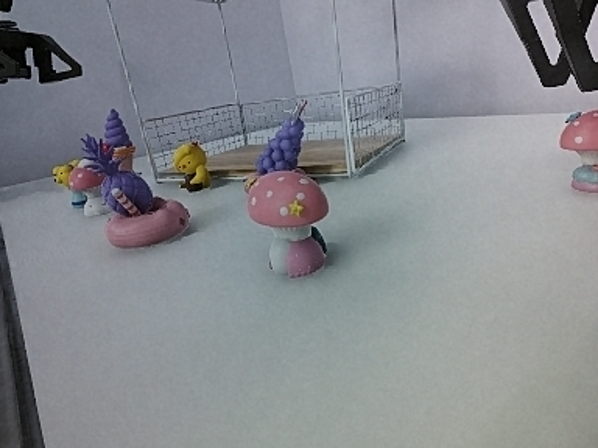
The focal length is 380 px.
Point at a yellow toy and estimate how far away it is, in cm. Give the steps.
Pixel: (198, 176)
Endpoints: (185, 144), (198, 191)
Size in pixels = sqrt((198 - 185)**2 + (191 - 144)**2) = 49 px
Actual size ~ 5.5 cm
Distance from the camera = focal length * actual size / size in pixels = 380 * 5.5 / 49 = 42.7 cm
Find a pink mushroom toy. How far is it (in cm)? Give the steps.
Pixel: (281, 204)
Endpoints: (274, 171), (312, 271)
Size in pixels = sqrt((312 - 274)**2 + (271 - 171)**2) = 107 px
Actual size ~ 5.8 cm
Distance from the camera = focal length * actual size / size in pixels = 380 * 5.8 / 107 = 20.6 cm
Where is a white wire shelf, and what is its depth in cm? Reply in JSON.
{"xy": [349, 156], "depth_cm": 38.9}
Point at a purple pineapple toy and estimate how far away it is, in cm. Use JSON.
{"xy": [134, 209], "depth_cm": 28.6}
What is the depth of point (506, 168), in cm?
35.6
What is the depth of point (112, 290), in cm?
23.0
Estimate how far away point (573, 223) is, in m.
0.227
